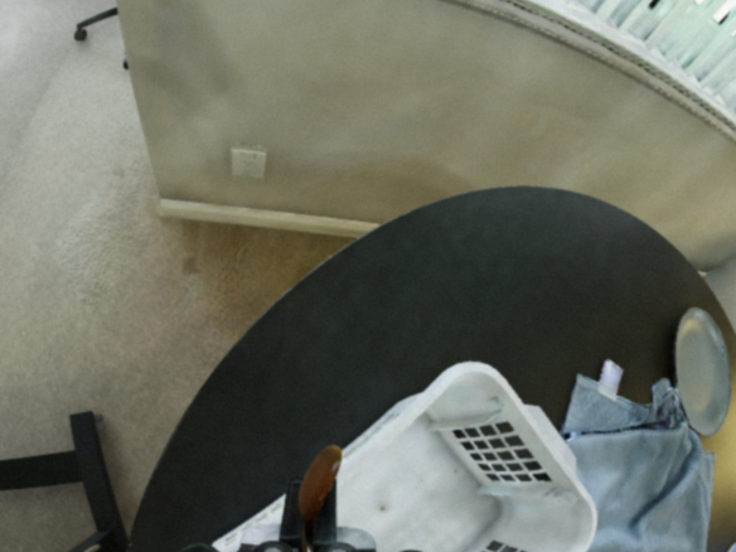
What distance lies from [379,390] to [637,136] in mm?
882

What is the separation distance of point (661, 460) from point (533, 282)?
286 millimetres

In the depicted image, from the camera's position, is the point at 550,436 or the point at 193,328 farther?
the point at 193,328

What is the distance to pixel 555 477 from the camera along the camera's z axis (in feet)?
0.856

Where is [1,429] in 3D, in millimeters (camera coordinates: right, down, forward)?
(-978, 446, 748)

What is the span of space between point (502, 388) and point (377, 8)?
1.843 ft

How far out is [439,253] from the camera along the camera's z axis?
0.419 metres

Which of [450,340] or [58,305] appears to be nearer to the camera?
[450,340]

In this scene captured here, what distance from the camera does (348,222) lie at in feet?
3.854

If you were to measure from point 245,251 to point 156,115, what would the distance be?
0.498 metres

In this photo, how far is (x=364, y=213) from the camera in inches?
45.40

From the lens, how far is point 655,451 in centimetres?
37.9

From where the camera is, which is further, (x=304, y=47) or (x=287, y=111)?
(x=287, y=111)

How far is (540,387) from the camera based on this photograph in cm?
40.1

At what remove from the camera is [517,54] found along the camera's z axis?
617mm

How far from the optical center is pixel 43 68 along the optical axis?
1.127 metres

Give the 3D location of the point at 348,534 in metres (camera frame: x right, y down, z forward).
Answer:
(-0.004, 0.081, 0.111)
